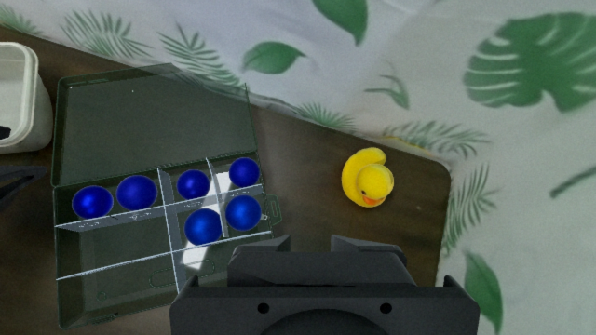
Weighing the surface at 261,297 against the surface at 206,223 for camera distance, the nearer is the surface at 261,297.
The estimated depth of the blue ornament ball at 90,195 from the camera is 0.412 m.
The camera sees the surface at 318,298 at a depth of 0.093 m.
